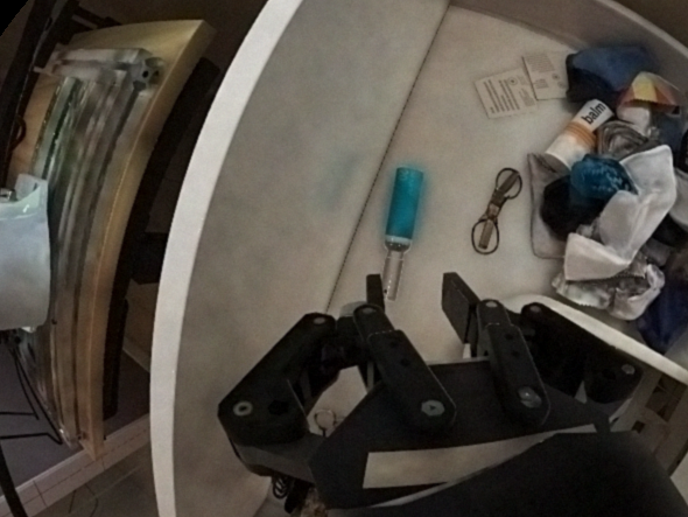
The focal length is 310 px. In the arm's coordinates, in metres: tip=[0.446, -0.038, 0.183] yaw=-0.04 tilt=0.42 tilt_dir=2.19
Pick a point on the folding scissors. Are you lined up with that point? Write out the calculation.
Folding scissors: pixel (492, 212)
Spot straight below the gripper: (421, 275)
Offset right in the picture ≈ 0.063 m
Offset up in the picture ≈ 0.054 m
Picture right, in the arm's axes = (cos(yaw), sin(yaw)) = (cos(-0.04), sin(-0.04)) = (0.999, -0.040)
Picture up, in the arm's axes = (-sin(yaw), cos(yaw)) = (0.040, 0.999)
Move = offset right × picture right + offset up × picture up = 0.063 × (0.999, -0.040) + 0.054 × (0.040, 0.999) = (0.065, 0.051) m
New position = tip + move = (0.446, -0.038) + (0.065, 0.051) = (0.511, 0.013) m
Length of the move = √(0.065² + 0.051²) = 0.083 m
Lined up (within 0.02 m)? 0.083 ≥ 0.02, so no
